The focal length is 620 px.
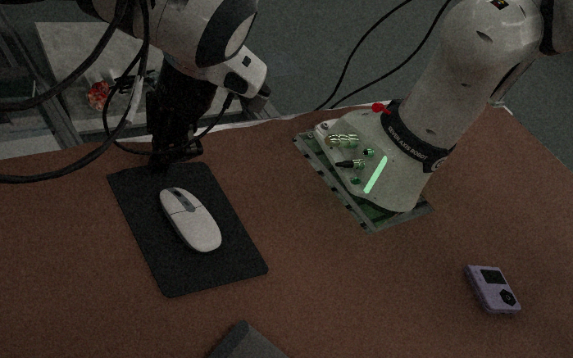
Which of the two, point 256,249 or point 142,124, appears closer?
point 256,249

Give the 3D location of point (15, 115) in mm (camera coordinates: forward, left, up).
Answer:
(1311, 581, 135)

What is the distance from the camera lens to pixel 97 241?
2.473 ft

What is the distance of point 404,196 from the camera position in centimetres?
103.9

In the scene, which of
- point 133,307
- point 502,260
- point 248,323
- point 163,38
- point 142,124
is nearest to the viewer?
point 163,38

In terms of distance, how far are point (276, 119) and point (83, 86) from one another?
44.02 inches

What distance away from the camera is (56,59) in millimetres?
2040

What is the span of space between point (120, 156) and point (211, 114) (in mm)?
1368

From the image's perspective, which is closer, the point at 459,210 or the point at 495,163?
the point at 459,210

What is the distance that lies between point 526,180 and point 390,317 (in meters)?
0.653

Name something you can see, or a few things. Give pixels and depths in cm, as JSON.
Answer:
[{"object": "white computer mouse", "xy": [184, 222], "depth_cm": 80.7}, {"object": "light purple gadget", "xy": [490, 278], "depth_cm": 103.6}]

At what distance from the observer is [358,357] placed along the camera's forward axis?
0.813m

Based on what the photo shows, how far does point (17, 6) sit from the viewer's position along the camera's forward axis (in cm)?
221.5

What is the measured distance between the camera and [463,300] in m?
0.993

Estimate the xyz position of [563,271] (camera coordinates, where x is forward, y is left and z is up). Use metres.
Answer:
(1.188, -0.532, -0.178)

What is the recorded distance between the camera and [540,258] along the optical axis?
1183 millimetres

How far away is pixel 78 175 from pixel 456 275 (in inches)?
24.46

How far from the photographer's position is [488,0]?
0.800 metres
